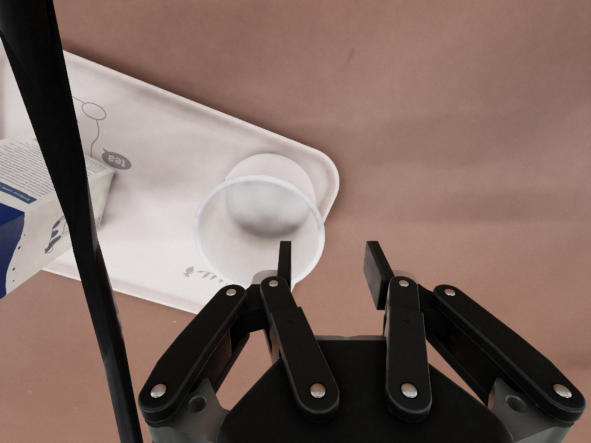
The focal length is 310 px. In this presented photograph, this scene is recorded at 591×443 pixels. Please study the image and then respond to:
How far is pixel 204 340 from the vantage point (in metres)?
0.11

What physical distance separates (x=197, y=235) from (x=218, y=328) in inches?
4.62

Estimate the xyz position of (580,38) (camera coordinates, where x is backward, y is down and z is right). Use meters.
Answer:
(-0.250, -0.148, 0.231)

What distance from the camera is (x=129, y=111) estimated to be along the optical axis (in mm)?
270

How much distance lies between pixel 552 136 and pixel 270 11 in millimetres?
272

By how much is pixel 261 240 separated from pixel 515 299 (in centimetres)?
30.4

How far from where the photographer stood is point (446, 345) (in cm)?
13.4

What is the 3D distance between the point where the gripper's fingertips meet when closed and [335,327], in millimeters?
223

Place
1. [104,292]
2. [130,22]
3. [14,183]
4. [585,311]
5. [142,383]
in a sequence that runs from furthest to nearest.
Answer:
1. [142,383]
2. [585,311]
3. [130,22]
4. [14,183]
5. [104,292]

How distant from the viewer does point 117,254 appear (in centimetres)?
33.2

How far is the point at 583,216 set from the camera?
316 millimetres

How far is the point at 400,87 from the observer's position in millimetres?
266

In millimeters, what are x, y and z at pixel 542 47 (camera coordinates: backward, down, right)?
(-253, -143, 202)

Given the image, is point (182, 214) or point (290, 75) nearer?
point (290, 75)

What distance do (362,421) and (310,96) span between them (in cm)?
24.5

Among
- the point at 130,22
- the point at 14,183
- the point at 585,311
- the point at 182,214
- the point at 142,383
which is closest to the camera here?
the point at 14,183

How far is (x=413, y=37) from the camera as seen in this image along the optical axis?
9.84 inches

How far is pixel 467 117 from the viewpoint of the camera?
0.28 metres

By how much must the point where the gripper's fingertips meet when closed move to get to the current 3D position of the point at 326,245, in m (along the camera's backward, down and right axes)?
(-0.143, 0.006, 0.014)

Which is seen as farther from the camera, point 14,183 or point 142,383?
point 142,383

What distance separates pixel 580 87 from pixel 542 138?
47 mm

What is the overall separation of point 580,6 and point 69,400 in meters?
0.71

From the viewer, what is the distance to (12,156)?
22.9 cm

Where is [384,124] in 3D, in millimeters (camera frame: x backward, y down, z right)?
(-278, -88, 80)

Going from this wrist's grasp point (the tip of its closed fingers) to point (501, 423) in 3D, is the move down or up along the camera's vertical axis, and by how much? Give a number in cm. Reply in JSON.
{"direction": "down", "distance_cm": 3.8}

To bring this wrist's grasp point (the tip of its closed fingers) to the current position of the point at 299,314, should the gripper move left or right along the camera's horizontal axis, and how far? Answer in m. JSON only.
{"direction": "left", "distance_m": 0.018}

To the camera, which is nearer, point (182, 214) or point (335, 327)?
point (182, 214)
